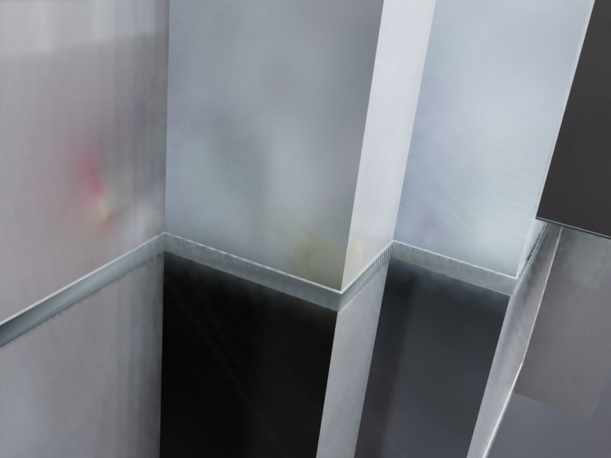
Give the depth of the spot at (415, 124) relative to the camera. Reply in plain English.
It's 1129 mm away.
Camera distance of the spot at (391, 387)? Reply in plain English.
The spot at (391, 387) sits about 1330 mm away.
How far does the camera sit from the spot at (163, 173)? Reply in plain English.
Roughly 1103 mm from the viewpoint.
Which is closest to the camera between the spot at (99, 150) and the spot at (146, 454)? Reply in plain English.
The spot at (99, 150) is closest.
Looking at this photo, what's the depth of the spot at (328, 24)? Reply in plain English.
Roughly 903 mm from the viewpoint.
